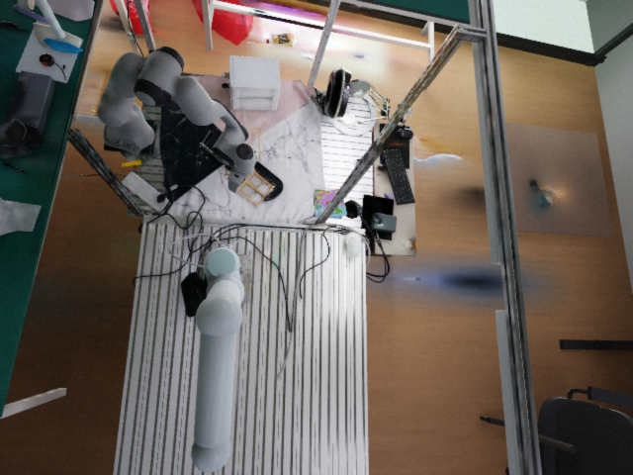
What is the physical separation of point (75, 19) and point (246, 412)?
2089mm

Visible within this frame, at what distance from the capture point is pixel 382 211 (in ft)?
6.862

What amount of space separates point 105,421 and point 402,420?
5.945ft

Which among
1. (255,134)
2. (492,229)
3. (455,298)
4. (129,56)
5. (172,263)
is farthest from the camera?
(455,298)

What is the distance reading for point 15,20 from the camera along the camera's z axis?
6.479 feet

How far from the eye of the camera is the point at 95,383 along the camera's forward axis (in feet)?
7.664

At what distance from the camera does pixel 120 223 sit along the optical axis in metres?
2.567

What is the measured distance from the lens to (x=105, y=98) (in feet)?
5.005

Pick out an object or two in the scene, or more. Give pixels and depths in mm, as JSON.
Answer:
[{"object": "long grey box", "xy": [34, 95], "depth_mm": 1849}, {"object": "white power strip", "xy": [150, 192], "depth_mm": 1875}, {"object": "wooden window", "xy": [247, 188], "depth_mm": 1989}, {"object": "white drawer box", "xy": [254, 90], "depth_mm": 1954}, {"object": "black ring", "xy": [338, 76], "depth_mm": 1952}, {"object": "black keyboard", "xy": [399, 186], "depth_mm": 2145}]

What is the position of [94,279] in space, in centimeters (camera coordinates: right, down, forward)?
(-136.7, 25.9, 246.2)

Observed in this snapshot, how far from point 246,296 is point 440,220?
5.869 feet

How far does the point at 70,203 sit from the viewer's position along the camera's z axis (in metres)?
2.537

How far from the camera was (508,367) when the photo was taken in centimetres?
102.5

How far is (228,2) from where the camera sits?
3.043 m

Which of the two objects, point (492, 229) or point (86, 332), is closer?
point (492, 229)

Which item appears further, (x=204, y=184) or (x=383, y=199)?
(x=383, y=199)

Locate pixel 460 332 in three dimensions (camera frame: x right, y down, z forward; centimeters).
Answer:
(102.3, 67.1, 284.1)

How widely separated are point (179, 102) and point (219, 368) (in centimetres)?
90.8
